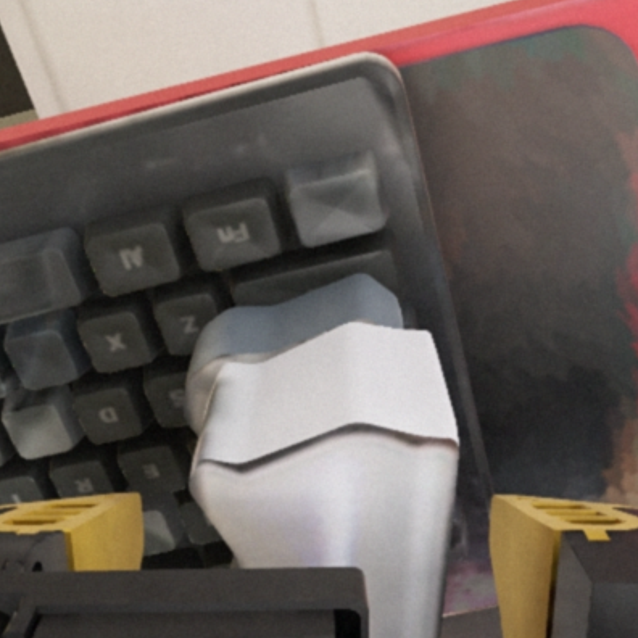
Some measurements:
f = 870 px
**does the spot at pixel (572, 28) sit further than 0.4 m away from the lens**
no

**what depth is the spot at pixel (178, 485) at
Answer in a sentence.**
It's 0.231 m away.

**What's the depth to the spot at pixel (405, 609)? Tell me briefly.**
0.160 m from the camera.

